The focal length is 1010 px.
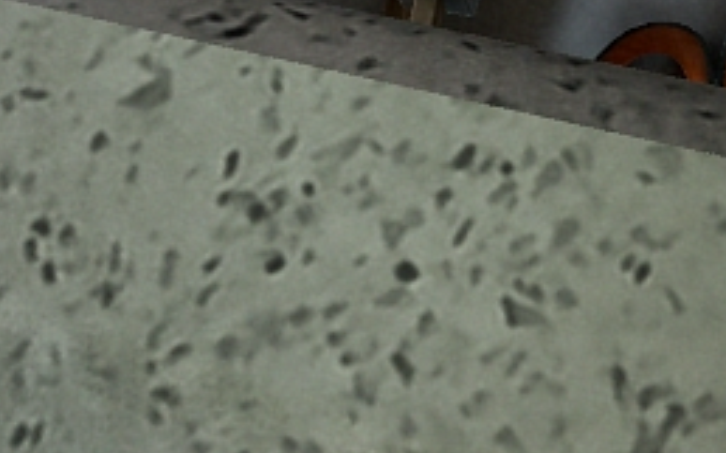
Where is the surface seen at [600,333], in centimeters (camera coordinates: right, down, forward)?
(3.0, 1.4, 12.6)

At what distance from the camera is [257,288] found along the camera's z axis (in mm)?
139

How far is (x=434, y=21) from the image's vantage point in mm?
231

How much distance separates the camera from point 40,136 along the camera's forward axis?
0.151 meters

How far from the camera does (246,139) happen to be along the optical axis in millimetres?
143

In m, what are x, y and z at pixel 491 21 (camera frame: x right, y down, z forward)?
(0.035, -0.057, 0.274)

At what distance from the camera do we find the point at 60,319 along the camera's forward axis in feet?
0.475

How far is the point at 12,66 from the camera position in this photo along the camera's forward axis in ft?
0.506

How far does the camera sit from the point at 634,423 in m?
0.123

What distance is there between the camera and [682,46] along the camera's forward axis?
24.3cm

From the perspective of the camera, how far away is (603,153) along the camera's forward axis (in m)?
0.130
